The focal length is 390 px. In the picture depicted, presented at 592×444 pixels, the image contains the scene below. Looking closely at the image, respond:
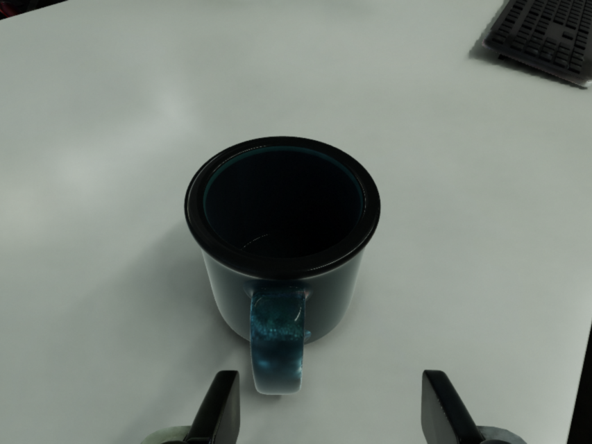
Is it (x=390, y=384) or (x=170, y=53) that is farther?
(x=170, y=53)

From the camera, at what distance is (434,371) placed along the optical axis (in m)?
0.127

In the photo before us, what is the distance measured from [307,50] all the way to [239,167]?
353mm

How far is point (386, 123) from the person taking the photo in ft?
1.368

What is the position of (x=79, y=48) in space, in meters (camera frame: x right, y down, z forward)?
(-0.271, -0.218, 0.508)

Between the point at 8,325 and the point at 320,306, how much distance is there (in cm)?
20.0

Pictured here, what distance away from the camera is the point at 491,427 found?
10.4cm

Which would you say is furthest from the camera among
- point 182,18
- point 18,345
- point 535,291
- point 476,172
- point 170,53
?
point 182,18

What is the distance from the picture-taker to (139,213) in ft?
1.061

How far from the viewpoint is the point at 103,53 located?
50.1 cm

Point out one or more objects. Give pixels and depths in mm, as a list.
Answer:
- dark blue mug (278, 221): 287 mm

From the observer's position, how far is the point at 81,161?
364 millimetres

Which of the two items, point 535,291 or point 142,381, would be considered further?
point 535,291

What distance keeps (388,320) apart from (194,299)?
0.434ft

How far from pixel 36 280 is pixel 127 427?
5.04 inches

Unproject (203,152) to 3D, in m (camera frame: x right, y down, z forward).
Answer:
(-0.087, -0.066, 0.377)

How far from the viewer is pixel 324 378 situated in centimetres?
23.7

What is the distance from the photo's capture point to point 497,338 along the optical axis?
25.4 cm
